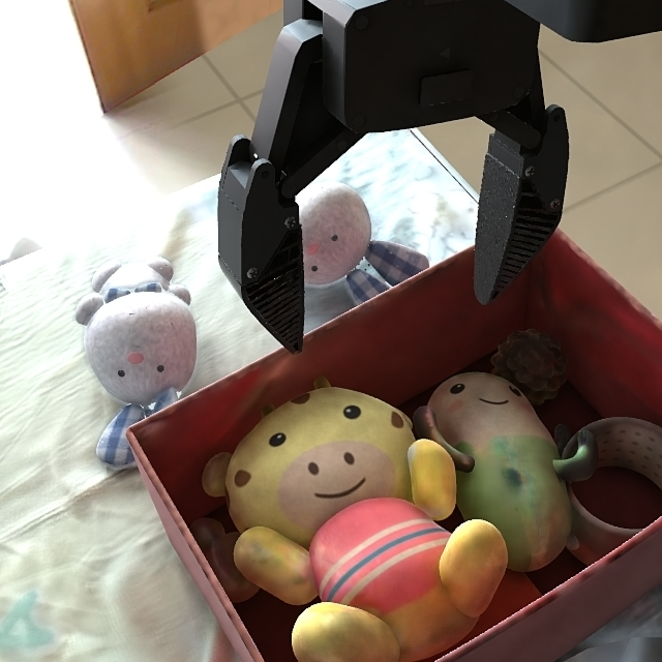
What's the distance from my viewpoint to the spot at pixel (230, 380)?
a) 339 millimetres b) 553 millimetres c) 208 millimetres
-> b
Find out if the plush toy at pixel (139, 306) is farther than 1000 millimetres from the camera
a) No b) Yes
-> a
which is nearer, the yellow plush giraffe at pixel (311, 529) or the spot at pixel (216, 330)
a) the yellow plush giraffe at pixel (311, 529) b) the spot at pixel (216, 330)
-> a
depth from camera for the brown pine cone at pixel (541, 371)
a) 384 millimetres b) 138 millimetres c) 230 millimetres d) 641 millimetres
-> d
Find the distance between the spot at pixel (269, 416) and the camera.
a) 311 millimetres b) 168 millimetres c) 91 millimetres d) 575 millimetres
-> d
What's the distance to the spot at pixel (541, 488) from the camera position?
a) 555 millimetres b) 3766 millimetres c) 1989 millimetres d) 1051 millimetres
-> a
